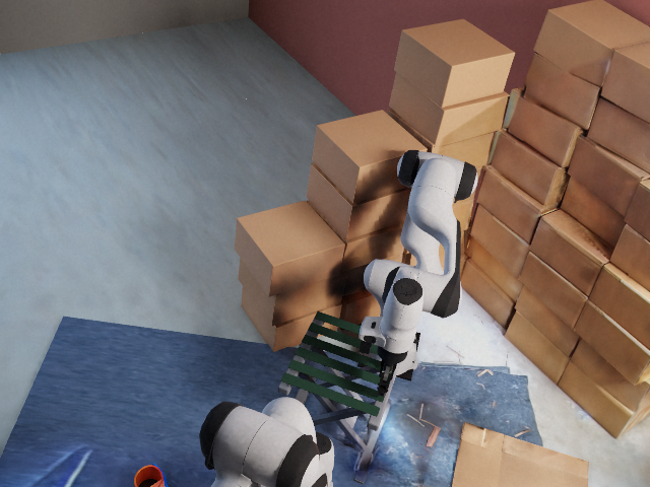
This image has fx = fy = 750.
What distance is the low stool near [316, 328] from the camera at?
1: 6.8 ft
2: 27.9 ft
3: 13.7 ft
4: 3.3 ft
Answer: 1
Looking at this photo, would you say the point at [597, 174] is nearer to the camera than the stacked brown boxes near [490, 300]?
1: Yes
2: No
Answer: 1
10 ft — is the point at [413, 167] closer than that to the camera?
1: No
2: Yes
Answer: 2
